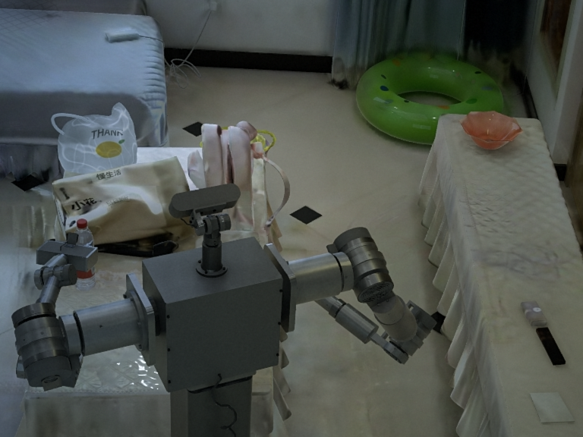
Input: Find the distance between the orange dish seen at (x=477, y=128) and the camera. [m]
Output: 4.38 m
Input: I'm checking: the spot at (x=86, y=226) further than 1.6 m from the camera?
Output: Yes
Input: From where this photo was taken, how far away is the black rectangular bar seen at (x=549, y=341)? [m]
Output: 3.38 m
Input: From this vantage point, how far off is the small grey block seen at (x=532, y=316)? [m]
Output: 3.46 m
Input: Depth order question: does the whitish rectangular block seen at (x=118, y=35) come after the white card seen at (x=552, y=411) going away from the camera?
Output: Yes
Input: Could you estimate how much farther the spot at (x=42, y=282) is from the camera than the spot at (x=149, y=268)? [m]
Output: 0.51 m
